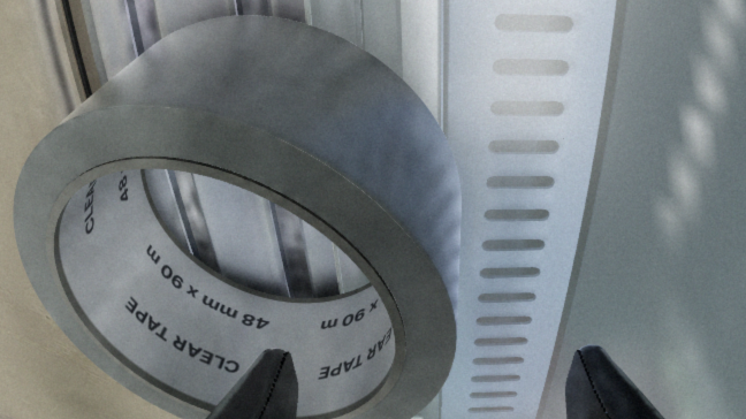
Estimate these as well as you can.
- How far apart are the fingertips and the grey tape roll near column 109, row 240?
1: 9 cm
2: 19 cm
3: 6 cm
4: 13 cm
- 1
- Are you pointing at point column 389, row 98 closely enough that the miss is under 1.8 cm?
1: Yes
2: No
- 2
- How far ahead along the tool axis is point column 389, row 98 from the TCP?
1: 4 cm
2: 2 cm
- 1
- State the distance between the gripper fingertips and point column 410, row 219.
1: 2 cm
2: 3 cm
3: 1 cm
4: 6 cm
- 2
